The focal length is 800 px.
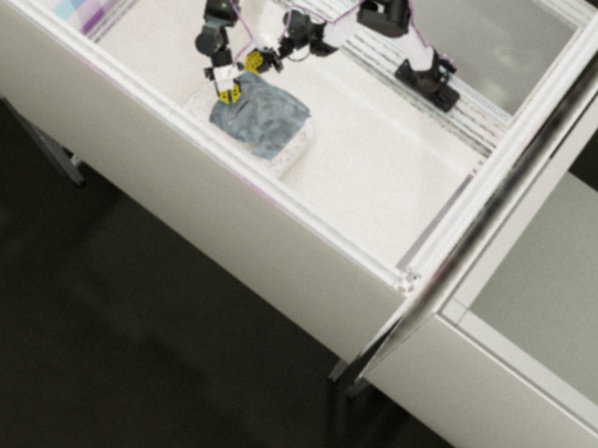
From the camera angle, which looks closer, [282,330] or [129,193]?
[129,193]

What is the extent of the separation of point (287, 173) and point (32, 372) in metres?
1.280

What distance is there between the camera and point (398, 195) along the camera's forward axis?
2.304m

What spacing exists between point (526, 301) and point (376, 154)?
600mm

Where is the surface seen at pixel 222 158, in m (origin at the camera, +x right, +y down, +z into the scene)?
(-0.126, -0.108, 1.332)

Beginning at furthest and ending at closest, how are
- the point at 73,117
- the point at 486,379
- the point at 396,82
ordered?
1. the point at 396,82
2. the point at 73,117
3. the point at 486,379

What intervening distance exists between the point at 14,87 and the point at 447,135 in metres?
1.200

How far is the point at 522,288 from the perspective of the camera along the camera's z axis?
2239 millimetres

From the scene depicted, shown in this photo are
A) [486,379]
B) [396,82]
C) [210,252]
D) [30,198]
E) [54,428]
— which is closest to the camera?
[486,379]

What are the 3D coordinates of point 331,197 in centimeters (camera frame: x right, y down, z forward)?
(9.2, -7.6, 229.6)

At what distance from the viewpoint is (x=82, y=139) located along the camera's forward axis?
2067mm

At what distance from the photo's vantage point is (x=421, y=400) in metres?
1.892

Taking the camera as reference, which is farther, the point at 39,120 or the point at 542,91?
the point at 39,120

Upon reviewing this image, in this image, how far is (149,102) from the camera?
135.6cm

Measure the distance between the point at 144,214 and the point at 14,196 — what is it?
49.1 centimetres

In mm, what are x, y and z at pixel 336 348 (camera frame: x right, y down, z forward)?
(103, 342, 2180)

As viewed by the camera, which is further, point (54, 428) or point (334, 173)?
point (54, 428)

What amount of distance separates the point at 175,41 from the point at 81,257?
994 mm

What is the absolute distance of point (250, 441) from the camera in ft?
9.311

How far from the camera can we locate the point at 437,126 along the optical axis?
236.5cm

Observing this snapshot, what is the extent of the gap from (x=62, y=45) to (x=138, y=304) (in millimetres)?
1687

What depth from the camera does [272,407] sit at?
113.09 inches

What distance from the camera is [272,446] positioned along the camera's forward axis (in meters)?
2.836
